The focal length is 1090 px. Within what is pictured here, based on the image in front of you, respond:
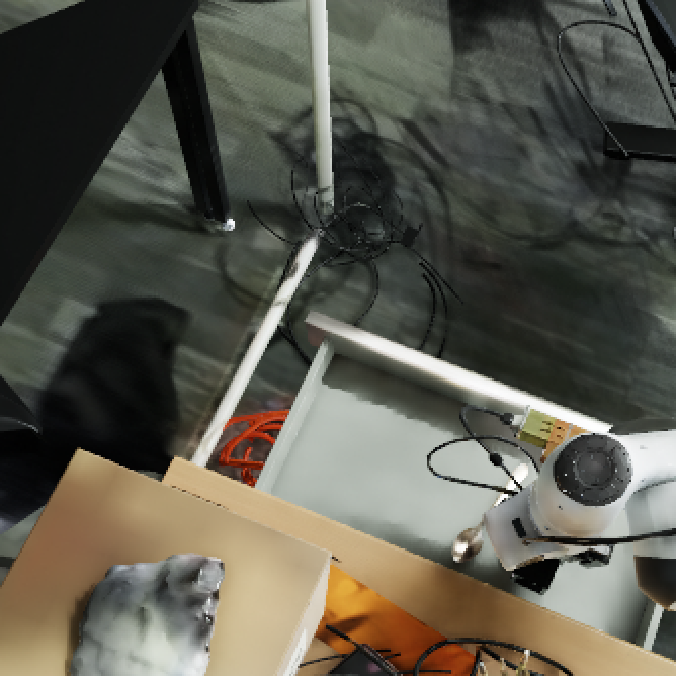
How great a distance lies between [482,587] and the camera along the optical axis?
1.179 meters

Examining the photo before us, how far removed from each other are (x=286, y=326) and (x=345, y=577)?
1.183 meters

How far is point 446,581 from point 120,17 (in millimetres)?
1041

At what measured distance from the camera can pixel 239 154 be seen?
2492mm

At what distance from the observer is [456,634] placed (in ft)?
3.807

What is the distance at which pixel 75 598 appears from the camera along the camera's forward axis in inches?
34.42

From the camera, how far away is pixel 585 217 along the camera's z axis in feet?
7.937

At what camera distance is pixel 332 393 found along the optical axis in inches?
56.46

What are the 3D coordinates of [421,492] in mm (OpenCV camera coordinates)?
(108, 197, 1380)

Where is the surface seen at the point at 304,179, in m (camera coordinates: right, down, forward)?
(-0.072, -0.354, 2.466)

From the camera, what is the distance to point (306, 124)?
99.27 inches

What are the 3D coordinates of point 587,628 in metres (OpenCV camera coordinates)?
(0.271, 0.315, 1.160)

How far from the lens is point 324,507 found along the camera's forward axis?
4.512 ft

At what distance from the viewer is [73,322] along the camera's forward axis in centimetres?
233.8
